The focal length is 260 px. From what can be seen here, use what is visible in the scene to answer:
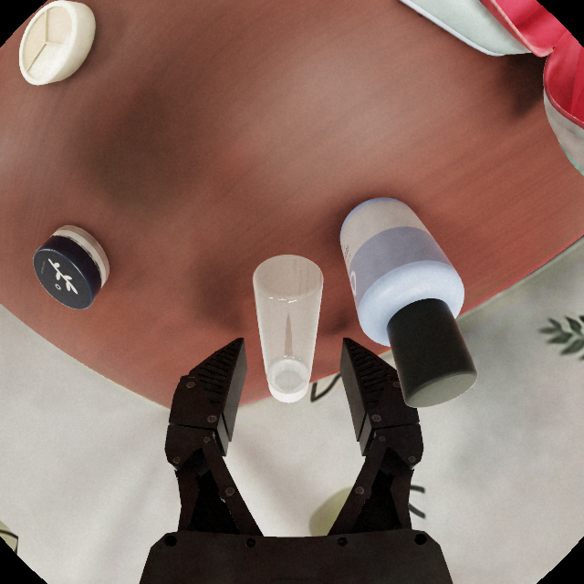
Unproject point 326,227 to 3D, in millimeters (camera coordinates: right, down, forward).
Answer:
(18, -34, 136)

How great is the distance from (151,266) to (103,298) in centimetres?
6.9

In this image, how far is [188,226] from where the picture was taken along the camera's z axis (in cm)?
13.5

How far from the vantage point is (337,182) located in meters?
0.118

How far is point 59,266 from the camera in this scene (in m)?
0.116

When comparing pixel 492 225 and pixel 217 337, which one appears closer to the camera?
pixel 492 225

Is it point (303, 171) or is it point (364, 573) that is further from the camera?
point (303, 171)

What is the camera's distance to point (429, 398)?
0.072 m

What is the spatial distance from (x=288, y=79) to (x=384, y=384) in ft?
0.502

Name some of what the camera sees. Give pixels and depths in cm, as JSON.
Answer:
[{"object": "clear bottle", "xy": [301, 278], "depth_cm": 13.2}, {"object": "blue bottle", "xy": [386, 240], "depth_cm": 9.6}, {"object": "round cream jar", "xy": [99, 255], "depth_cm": 13.8}]

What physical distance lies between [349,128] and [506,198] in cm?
10.8

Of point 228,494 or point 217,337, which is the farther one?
point 217,337

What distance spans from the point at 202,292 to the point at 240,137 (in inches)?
4.10

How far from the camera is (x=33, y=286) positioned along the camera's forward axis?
16.4cm

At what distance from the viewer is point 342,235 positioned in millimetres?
129

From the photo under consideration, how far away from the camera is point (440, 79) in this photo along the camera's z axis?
0.253 feet

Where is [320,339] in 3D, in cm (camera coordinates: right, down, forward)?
(2.3, 3.8, 20.6)

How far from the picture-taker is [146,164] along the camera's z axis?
108 millimetres
